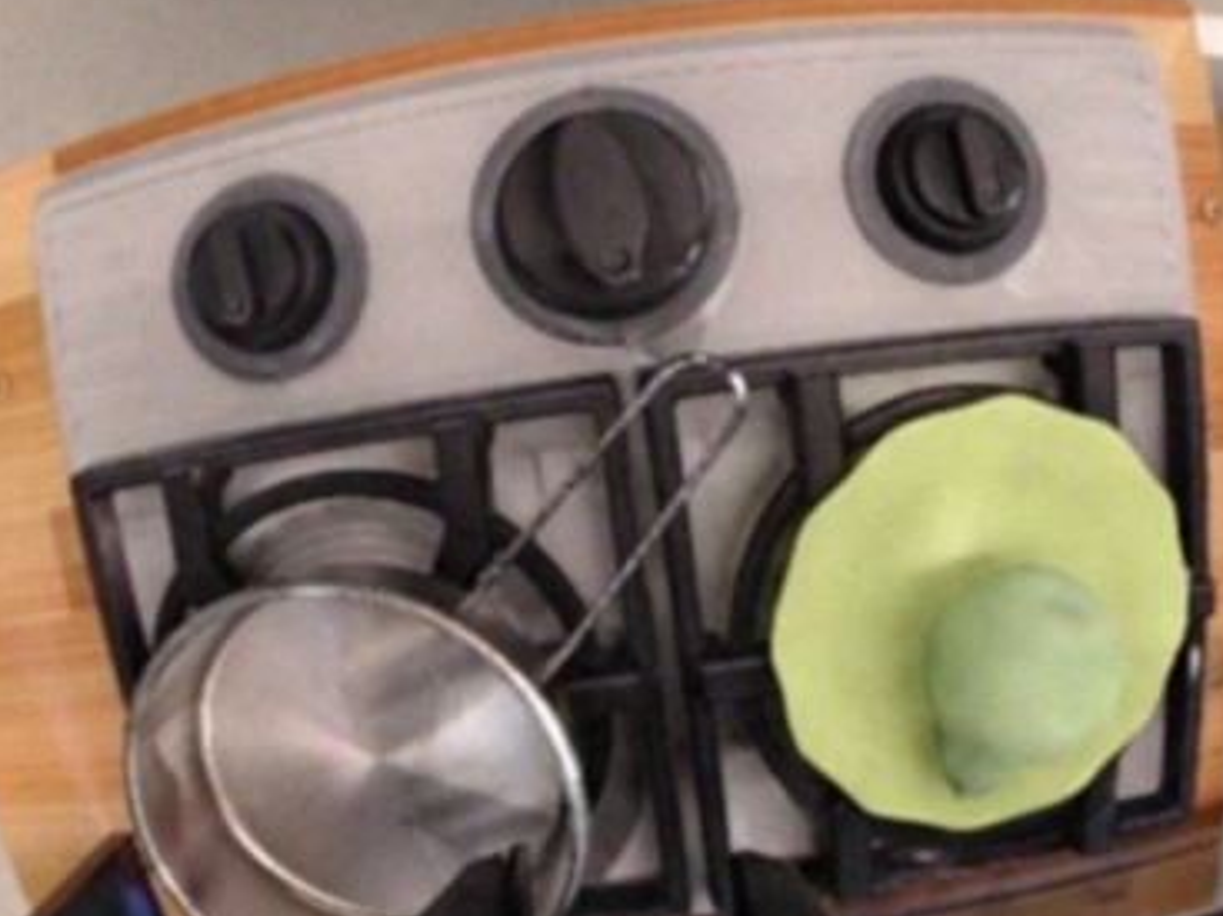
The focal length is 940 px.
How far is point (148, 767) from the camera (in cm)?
17.9
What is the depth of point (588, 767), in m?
0.211
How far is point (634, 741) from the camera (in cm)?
22.5
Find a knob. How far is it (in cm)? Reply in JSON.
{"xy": [638, 204], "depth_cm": 17.6}
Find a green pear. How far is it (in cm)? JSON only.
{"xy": [1018, 654], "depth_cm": 15.9}
